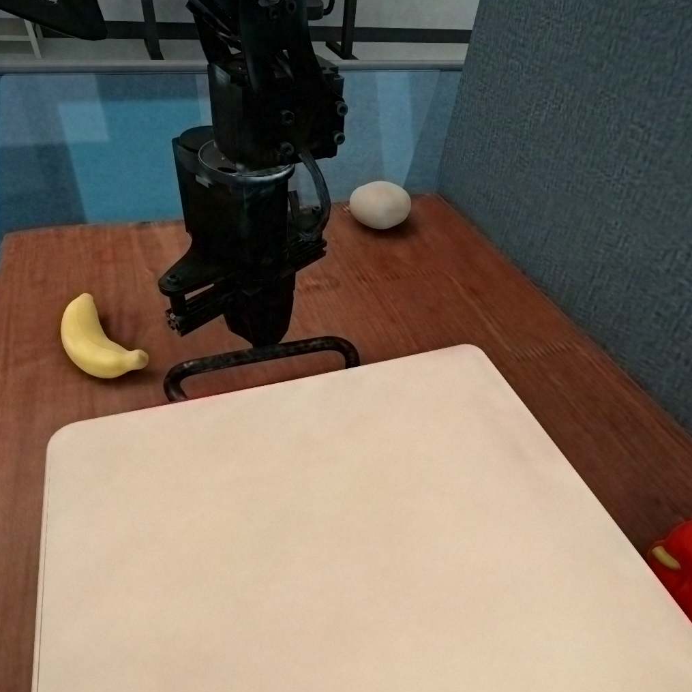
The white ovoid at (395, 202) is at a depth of 41.1 cm.
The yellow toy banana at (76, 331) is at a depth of 27.9 cm.
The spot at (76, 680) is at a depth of 10.0 cm.
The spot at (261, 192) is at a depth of 20.0 cm.
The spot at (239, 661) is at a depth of 10.6 cm.
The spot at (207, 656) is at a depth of 10.6 cm.
